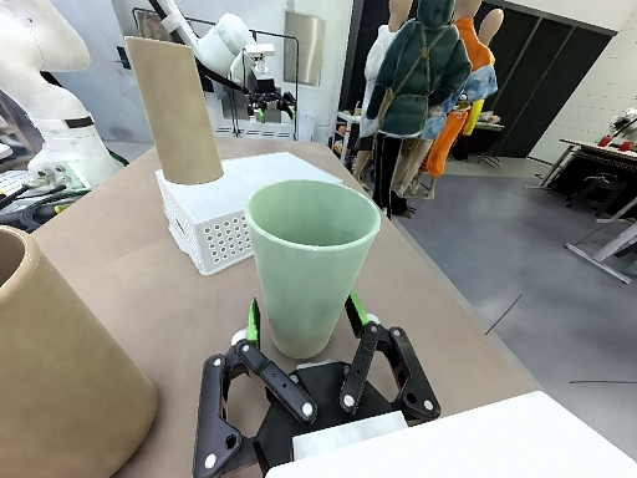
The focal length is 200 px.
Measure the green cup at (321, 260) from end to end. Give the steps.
Actual span ≈ 12.2 cm
Edges: (303, 178), (336, 322)
Apparent span = √((336 − 303)² + (322 − 178)²) = 148 px
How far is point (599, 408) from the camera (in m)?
1.004
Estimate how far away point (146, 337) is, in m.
0.208
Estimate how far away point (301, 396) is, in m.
0.121
